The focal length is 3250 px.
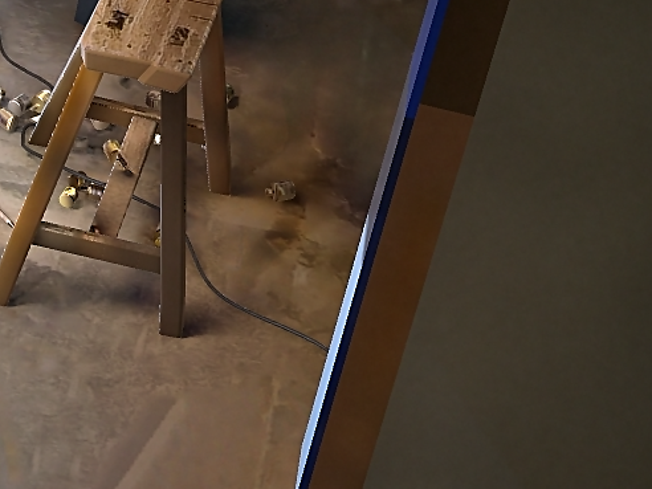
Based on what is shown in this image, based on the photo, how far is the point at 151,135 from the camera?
4564mm

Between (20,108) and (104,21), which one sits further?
(20,108)

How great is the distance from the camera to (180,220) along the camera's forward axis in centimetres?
428.6

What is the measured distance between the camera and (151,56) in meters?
4.137

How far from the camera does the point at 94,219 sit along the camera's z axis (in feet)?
14.305

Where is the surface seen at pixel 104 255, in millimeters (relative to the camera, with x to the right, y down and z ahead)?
(-296, 14, 4327)

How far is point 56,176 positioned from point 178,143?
0.569 ft

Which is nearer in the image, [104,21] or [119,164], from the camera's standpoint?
[104,21]

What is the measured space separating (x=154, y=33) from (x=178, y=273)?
34.2cm

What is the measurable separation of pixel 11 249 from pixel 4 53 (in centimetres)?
56.5

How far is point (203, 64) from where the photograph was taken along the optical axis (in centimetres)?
446.3

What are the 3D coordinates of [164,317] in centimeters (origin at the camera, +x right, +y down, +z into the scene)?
(-21.6, 9.8, 435.5)

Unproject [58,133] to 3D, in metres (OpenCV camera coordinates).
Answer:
(-0.350, -0.146, 4.250)

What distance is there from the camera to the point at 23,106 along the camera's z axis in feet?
15.437

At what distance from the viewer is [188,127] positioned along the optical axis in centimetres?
460.6

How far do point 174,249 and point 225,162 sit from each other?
0.331 meters

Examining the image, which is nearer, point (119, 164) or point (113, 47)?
point (113, 47)

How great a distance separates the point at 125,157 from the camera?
14.775ft

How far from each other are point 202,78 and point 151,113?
15.0 centimetres

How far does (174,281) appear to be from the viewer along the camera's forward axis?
432.9cm

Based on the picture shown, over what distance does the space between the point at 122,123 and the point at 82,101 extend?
38.7cm
